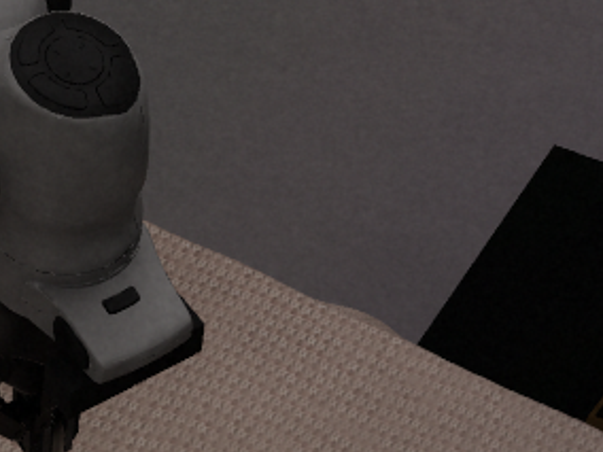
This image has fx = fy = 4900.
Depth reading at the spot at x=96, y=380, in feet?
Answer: 9 feet.
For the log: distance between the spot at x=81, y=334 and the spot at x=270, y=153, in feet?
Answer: 5 feet.
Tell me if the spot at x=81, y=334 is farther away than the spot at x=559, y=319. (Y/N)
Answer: N.
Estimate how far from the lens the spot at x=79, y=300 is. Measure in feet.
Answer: 9 feet.
